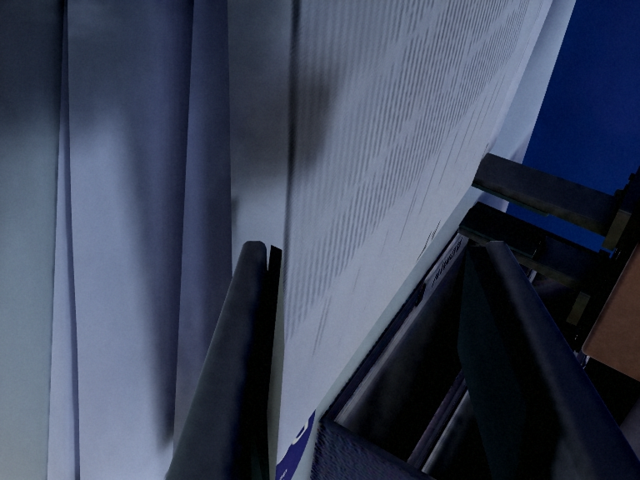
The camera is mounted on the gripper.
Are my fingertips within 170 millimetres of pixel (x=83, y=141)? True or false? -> true
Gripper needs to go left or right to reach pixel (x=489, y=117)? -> right
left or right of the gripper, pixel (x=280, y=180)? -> left
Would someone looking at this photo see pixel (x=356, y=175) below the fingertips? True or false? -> false
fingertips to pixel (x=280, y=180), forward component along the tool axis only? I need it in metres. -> 0.023 metres
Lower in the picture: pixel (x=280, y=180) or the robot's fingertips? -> the robot's fingertips
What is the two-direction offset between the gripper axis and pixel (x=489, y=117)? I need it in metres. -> 0.064 metres right, then 0.032 metres down
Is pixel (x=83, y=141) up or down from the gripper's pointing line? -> up
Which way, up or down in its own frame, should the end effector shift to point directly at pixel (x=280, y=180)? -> up
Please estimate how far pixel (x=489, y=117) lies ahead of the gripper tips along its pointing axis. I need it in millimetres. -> 203 millimetres
